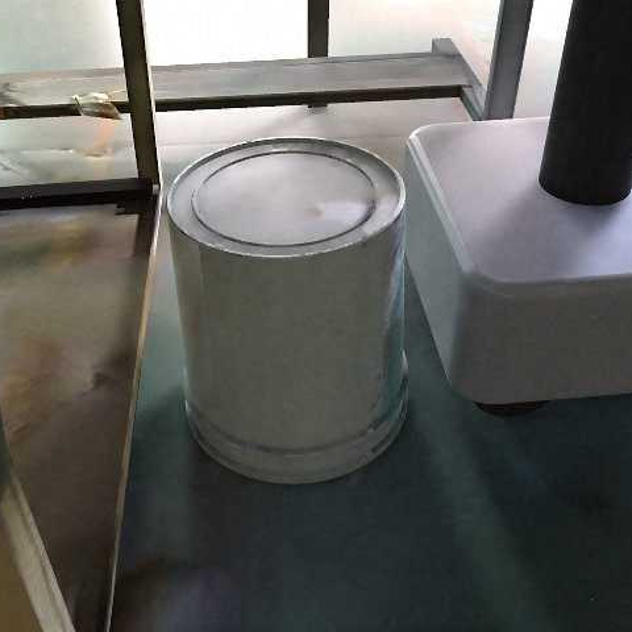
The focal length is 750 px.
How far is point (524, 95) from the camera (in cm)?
194.2
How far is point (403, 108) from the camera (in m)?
1.904
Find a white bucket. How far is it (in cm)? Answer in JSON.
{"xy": [248, 285], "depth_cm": 82.2}
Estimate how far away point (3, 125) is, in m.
1.903
